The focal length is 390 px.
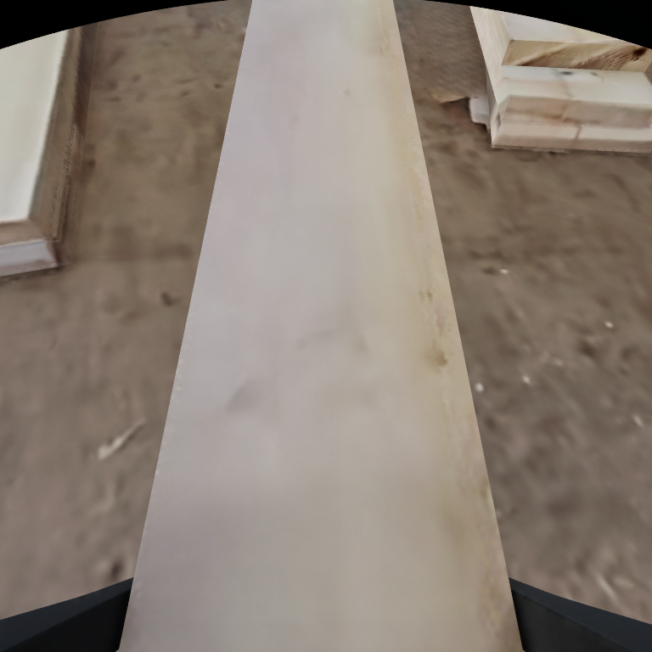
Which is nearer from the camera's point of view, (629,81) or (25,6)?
(25,6)

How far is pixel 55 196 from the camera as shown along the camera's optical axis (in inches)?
11.40

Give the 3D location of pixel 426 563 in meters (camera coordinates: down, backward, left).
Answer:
(0.049, -0.079, -0.021)

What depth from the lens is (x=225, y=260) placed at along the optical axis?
119 mm

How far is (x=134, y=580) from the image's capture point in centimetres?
7.8

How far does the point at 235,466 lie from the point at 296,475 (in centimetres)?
1.4

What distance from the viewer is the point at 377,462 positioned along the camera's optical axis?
89 millimetres

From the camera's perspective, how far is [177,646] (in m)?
0.072

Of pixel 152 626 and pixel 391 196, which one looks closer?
pixel 152 626

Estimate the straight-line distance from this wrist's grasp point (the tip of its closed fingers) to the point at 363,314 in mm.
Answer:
75

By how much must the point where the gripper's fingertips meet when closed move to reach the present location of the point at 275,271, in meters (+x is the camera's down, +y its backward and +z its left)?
(-0.087, -0.012, 0.014)

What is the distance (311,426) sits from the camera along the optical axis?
0.093 meters

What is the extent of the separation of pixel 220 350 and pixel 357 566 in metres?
0.060

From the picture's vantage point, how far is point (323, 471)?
0.088 metres

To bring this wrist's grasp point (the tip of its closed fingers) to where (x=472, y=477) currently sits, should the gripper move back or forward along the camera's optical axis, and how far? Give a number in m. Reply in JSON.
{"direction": "back", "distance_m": 0.017}

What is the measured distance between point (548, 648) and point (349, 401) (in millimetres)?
57

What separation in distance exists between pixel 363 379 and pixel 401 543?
1.46 inches

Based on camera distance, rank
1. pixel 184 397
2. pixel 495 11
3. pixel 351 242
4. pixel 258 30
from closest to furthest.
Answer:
1. pixel 184 397
2. pixel 351 242
3. pixel 258 30
4. pixel 495 11

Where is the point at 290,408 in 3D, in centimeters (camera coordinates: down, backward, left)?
(2.0, -9.5, 0.9)

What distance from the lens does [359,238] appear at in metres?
0.123

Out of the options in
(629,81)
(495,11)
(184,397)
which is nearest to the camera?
(184,397)

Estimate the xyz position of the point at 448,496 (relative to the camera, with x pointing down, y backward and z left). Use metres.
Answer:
(0.038, -0.085, -0.027)

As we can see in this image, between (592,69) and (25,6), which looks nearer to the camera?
(25,6)

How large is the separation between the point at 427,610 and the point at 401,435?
0.112ft

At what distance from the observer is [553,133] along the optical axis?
366 mm

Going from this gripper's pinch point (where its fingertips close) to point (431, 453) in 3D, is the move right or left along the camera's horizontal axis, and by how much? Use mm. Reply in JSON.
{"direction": "right", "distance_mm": 26}

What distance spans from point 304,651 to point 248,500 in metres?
0.029
